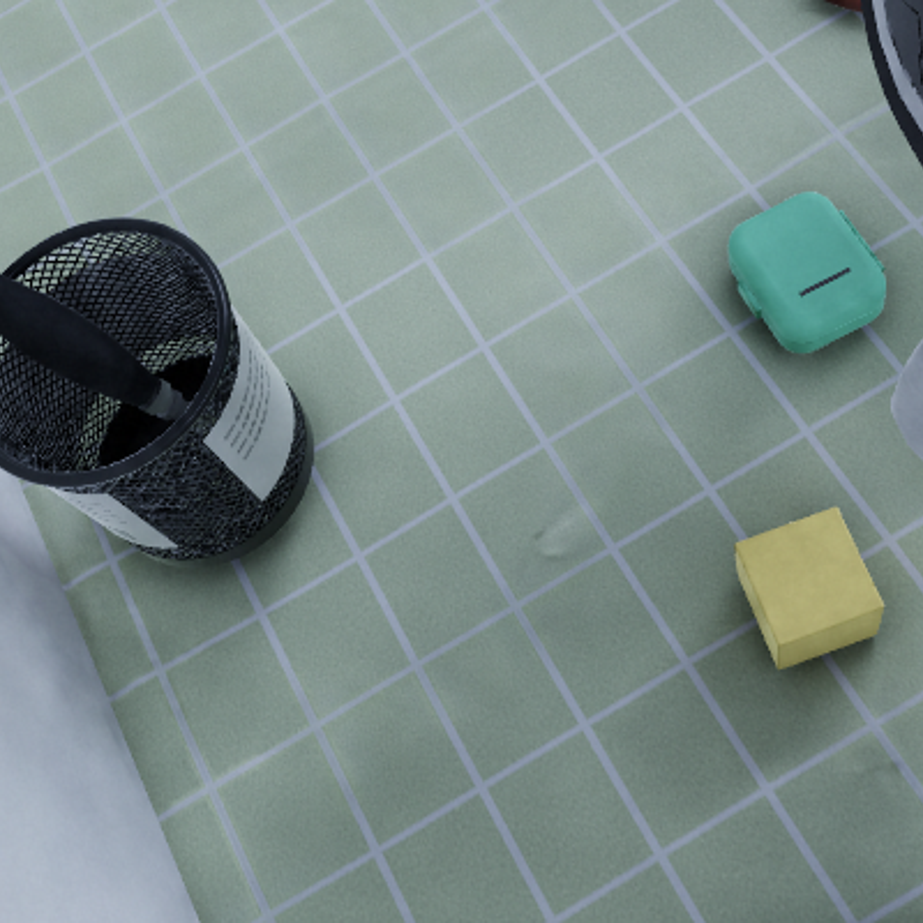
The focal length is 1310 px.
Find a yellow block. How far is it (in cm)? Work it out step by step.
Position in the image: (808, 568)
Edge pixels: (786, 523), (833, 650)
Apparent size = √((833 - 786)² + (650 - 523)²) = 135 px
Physical size ≈ 4.4 cm
Depth = focal length · physical size / apparent size = 1310 · 4.4 / 135 = 42.7 cm
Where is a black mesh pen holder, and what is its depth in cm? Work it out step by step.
Position in the image: (137, 460)
Edge pixels: (78, 507), (219, 269)
Apparent size = √((219 - 78)² + (507 - 269)²) = 277 px
Physical size ≈ 8.6 cm
Depth = focal length · physical size / apparent size = 1310 · 8.6 / 277 = 40.7 cm
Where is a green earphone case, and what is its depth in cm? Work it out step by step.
Position in the image: (831, 264)
Edge pixels: (765, 210), (847, 334)
Apparent size = √((847 - 765)² + (334 - 210)²) = 149 px
Physical size ≈ 5.3 cm
Depth = focal length · physical size / apparent size = 1310 · 5.3 / 149 = 46.6 cm
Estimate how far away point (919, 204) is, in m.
0.47
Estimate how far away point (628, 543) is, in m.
0.45
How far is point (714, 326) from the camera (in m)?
0.47
